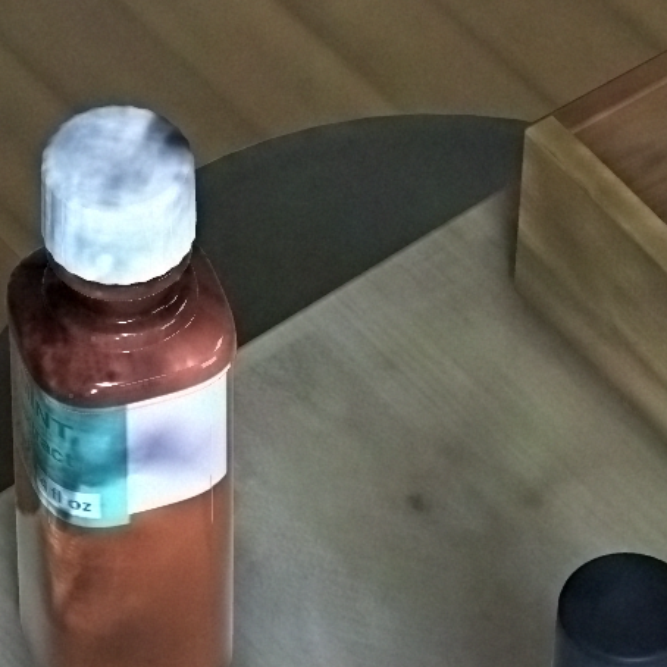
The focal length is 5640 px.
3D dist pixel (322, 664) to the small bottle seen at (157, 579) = 6 centimeters
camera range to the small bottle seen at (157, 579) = 110 centimeters
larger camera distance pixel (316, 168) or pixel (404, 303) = Pixel (316, 168)
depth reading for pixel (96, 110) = 104 centimeters
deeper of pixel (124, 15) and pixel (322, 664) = Pixel (124, 15)
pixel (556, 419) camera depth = 118 centimeters
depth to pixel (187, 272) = 106 centimeters
